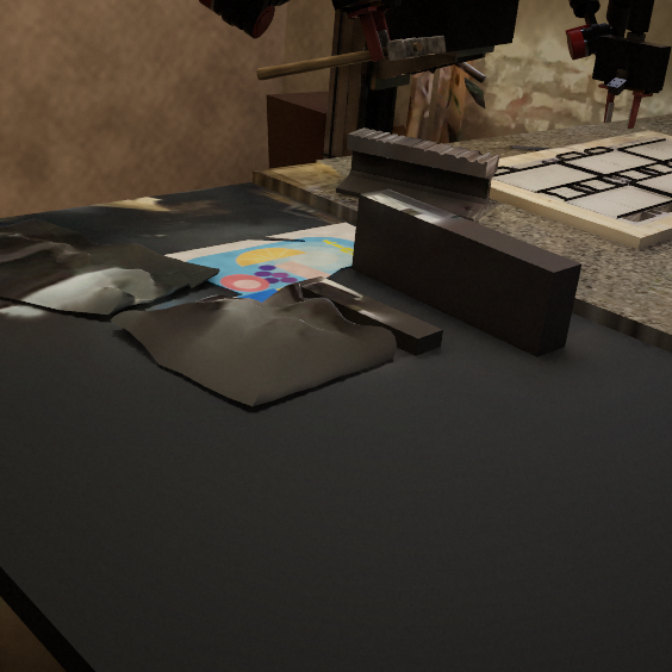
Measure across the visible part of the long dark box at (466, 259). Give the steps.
Physical size ≈ 12.0 cm
Edge pixels: (445, 313), (480, 224)
Size in the image = sqrt((480 - 445)^2 + (313 - 224)^2) = 96 px
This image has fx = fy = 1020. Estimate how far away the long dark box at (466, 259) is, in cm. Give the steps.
Distance = focal length * physical size / size in the image = 1020 * 12.0 / 96 = 127.5 cm
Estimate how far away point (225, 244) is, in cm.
144.5
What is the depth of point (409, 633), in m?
0.738
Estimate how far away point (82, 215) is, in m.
1.523
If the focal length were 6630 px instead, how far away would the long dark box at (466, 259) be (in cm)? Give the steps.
Distance = focal length * physical size / size in the image = 6630 * 12.0 / 96 = 828.8 cm
